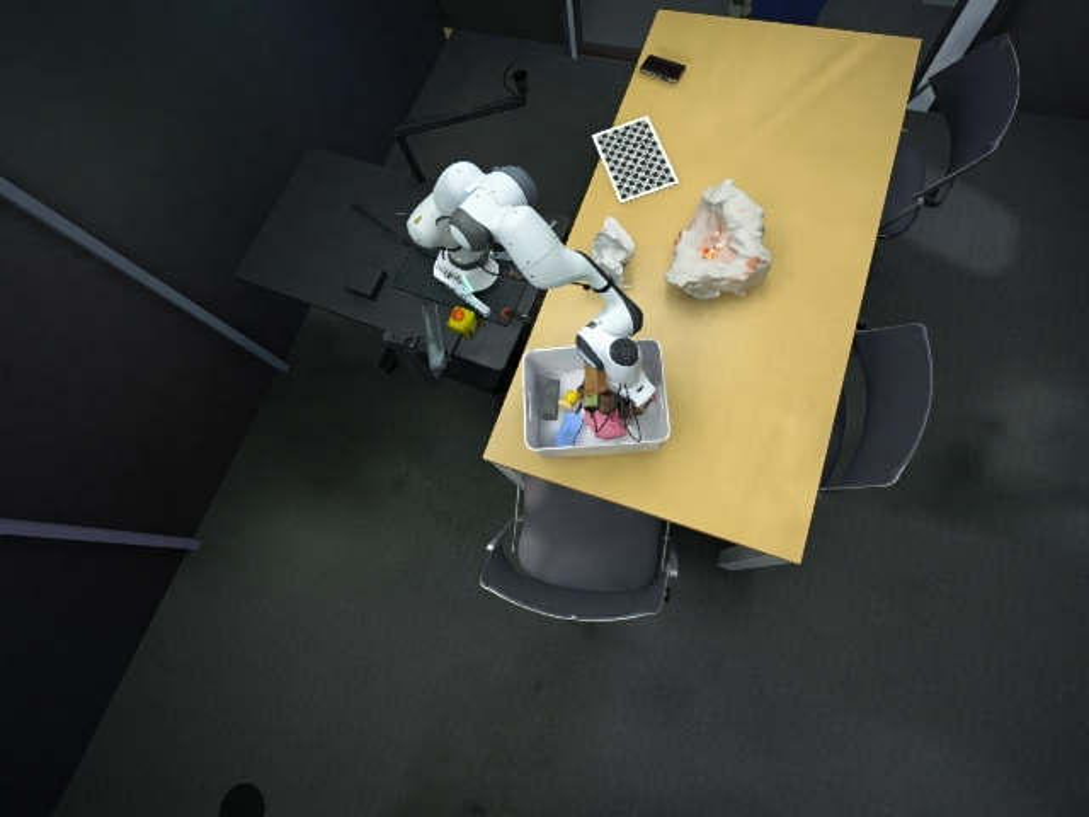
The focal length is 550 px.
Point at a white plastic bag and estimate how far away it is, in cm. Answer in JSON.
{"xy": [725, 215], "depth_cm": 159.4}
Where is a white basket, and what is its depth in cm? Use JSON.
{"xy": [543, 368], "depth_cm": 165.7}
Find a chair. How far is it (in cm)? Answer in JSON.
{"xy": [989, 91], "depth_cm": 165.6}
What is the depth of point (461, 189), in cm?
123.5
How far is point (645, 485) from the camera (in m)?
1.546
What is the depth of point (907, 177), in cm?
198.0
